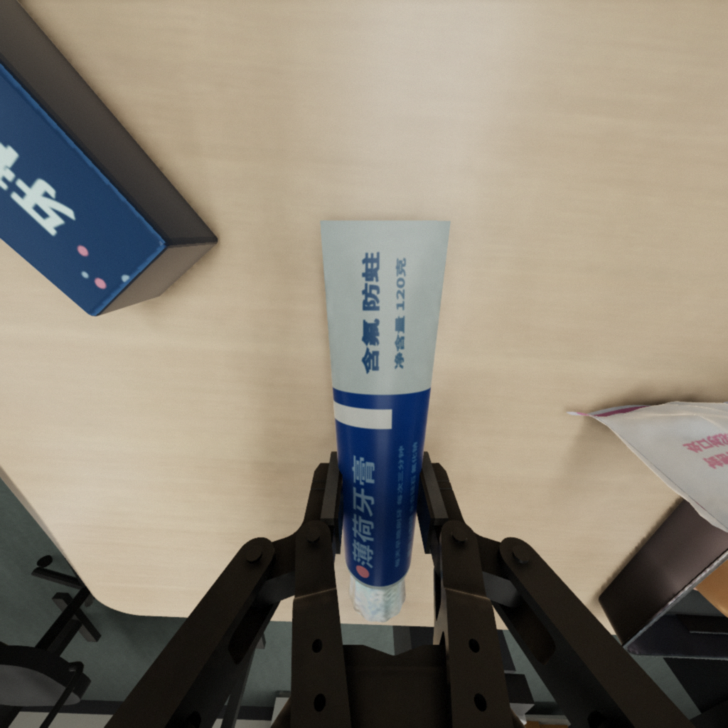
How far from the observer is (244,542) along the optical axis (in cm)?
24.5

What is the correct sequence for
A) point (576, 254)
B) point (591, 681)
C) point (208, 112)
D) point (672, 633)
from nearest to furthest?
point (591, 681)
point (208, 112)
point (576, 254)
point (672, 633)

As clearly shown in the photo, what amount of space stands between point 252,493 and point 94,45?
0.832 feet

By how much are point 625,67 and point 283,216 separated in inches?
5.96

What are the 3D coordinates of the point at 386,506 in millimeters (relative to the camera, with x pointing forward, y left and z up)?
(115, -9, -60)

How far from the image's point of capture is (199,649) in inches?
2.70

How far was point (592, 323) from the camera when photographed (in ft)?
0.50

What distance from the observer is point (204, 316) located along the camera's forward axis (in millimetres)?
154

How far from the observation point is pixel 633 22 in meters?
0.10

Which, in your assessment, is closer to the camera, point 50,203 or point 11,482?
point 50,203

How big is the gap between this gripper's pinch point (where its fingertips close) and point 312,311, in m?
0.09

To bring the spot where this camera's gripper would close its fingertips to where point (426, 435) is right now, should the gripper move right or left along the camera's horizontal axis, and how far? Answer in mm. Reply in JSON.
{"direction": "right", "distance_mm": 36}

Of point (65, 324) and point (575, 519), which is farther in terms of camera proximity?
point (575, 519)

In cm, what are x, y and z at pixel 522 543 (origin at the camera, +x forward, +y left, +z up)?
(9.2, -5.3, -6.1)

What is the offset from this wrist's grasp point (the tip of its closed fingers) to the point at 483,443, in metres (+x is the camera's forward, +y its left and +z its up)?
(0.058, -0.076, -0.002)

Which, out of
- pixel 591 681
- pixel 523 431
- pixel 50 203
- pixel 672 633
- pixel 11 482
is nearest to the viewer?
pixel 591 681

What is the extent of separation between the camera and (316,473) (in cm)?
12.6

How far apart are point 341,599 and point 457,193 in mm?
371

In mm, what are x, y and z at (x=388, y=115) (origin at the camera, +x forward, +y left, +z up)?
(115, -10, 104)

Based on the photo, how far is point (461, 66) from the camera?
0.11 m

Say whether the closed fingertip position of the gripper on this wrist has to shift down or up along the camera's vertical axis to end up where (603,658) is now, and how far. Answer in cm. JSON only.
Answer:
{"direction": "down", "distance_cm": 1.9}

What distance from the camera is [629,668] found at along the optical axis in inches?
2.58

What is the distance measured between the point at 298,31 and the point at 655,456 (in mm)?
251

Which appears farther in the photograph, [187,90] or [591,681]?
[187,90]

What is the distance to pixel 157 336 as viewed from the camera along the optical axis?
15.9cm

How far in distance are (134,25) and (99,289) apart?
0.10 metres

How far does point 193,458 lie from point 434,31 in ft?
0.87
